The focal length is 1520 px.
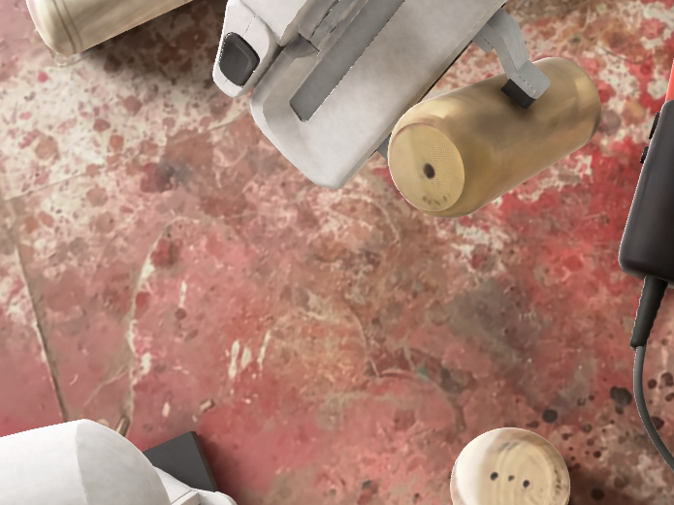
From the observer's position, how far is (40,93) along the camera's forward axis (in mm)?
1116

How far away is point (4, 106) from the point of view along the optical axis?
3.669 feet

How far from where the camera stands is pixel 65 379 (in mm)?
1082

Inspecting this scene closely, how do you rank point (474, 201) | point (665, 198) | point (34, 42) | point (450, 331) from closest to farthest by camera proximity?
point (474, 201), point (665, 198), point (450, 331), point (34, 42)

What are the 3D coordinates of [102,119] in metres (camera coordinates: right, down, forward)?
(-0.171, -0.097, 1.106)

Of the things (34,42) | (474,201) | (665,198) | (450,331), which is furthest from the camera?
(34,42)

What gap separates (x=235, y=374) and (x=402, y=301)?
12.8 cm

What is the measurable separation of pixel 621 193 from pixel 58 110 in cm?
40.9

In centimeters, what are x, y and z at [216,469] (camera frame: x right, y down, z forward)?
(-8.4, 15.1, 105.8)

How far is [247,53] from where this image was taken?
0.838 m

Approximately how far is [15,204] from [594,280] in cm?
41.9

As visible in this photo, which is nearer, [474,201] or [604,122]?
[474,201]

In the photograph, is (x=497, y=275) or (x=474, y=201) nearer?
(x=474, y=201)

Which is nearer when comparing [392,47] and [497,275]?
[392,47]

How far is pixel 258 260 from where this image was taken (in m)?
1.075

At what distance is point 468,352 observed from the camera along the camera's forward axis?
104.5cm

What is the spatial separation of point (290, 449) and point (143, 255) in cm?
17.5

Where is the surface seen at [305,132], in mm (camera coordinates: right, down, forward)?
(-18, -69, 867)

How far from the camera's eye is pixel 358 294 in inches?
41.80

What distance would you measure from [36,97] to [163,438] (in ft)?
0.880

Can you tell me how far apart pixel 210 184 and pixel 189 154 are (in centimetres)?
2.7

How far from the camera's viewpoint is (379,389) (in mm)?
1050

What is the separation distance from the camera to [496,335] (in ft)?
3.426
